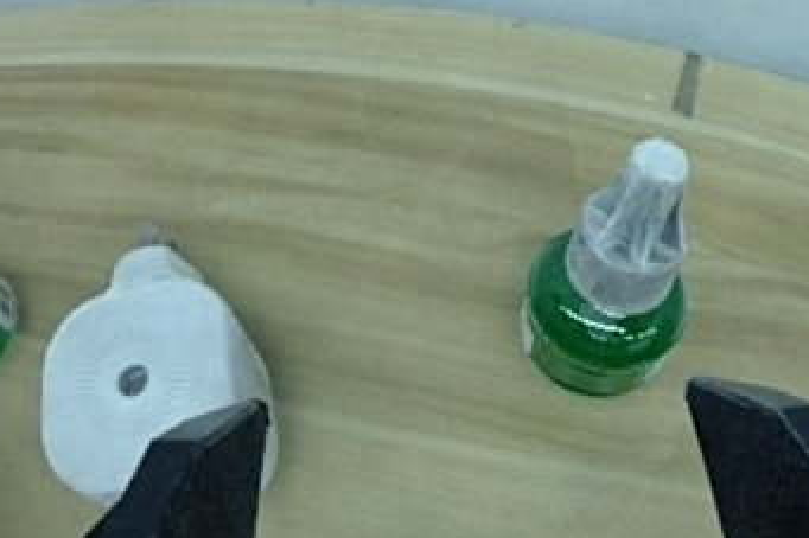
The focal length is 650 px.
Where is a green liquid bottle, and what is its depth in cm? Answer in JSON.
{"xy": [551, 328], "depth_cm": 16.4}
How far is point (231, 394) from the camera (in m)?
0.141
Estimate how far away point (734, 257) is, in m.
0.208
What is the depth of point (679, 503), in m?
0.171
